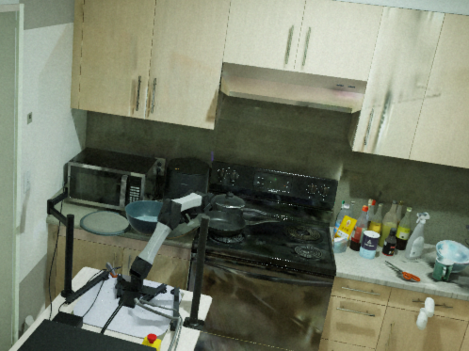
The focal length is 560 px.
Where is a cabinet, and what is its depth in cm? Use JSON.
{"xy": [278, 29], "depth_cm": 296.0}
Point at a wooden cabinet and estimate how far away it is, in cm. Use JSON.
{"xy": [193, 60], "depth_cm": 309.6}
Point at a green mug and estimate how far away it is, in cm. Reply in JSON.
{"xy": [438, 273], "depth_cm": 298.4}
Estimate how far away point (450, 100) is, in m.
2.894
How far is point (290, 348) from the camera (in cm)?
304.6
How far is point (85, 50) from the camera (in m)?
3.202
